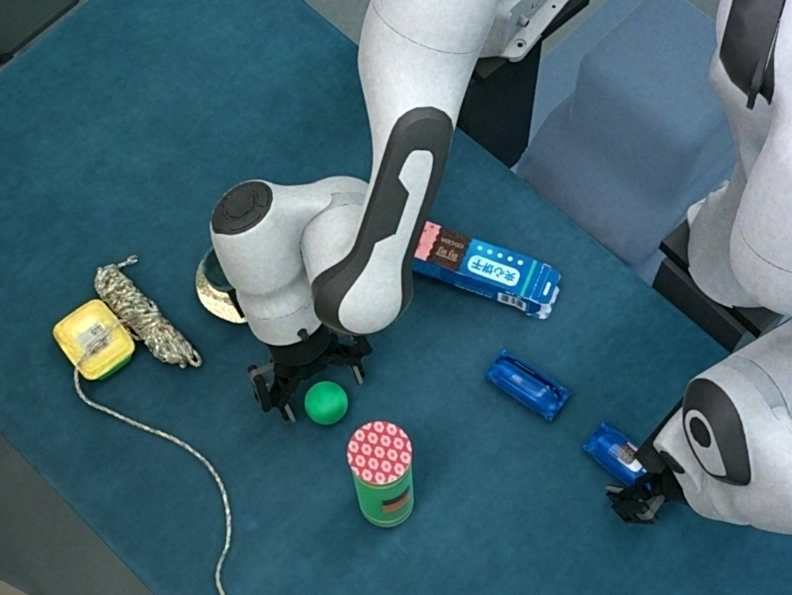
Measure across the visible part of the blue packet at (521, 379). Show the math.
True size ≈ 9.8 cm
Endpoints: (494, 361), (560, 406)
Size in pixels = sqrt((560 - 494)^2 + (406 - 361)^2) = 80 px
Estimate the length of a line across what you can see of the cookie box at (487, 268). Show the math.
True size ≈ 6.6 cm
Endpoints: (478, 293), (496, 246)
Size in pixels = sqrt((496 - 478)^2 + (293 - 246)^2) = 50 px
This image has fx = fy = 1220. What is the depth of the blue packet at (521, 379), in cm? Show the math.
Distance from the camera = focal length * true size / size in pixels = 1220 * 9.8 / 80 = 149.4 cm
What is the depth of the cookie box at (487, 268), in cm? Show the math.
Distance from the camera = focal length * true size / size in pixels = 1220 * 6.6 / 50 = 161.0 cm
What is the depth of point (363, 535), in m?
1.459
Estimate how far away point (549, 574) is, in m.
1.436
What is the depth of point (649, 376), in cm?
151.9
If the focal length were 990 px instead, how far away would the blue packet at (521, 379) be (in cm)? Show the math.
Distance from the camera = focal length * true size / size in pixels = 990 * 9.8 / 80 = 121.3 cm
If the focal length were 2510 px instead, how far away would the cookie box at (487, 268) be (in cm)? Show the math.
Distance from the camera = focal length * true size / size in pixels = 2510 * 6.6 / 50 = 331.3 cm
